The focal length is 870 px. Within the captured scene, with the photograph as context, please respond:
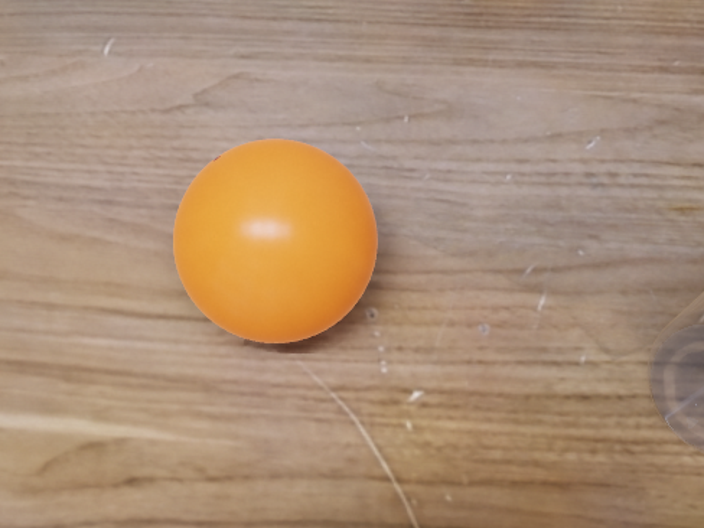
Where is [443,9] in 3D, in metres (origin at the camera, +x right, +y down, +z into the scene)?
(0.044, -0.121, 0.417)

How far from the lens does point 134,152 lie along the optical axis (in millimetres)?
378

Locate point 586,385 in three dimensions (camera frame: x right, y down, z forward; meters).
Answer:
(0.091, 0.048, 0.344)

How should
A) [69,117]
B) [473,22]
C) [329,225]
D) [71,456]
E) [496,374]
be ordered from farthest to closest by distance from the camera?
[473,22]
[69,117]
[496,374]
[71,456]
[329,225]

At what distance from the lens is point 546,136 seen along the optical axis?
0.390 m

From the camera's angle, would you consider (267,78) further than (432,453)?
Yes

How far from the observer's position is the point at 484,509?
32.3 centimetres

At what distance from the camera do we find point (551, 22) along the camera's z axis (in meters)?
0.416

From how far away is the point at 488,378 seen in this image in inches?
13.51

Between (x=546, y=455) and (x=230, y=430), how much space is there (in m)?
0.120

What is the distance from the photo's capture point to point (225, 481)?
1.058ft

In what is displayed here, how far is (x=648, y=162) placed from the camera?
387mm

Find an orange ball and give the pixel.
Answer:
(277, 261)

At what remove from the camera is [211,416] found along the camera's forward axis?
332 mm

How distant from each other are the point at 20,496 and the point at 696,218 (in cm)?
29.4

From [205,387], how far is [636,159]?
0.692ft

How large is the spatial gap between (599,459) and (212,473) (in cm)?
14.6

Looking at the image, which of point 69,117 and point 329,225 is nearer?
point 329,225
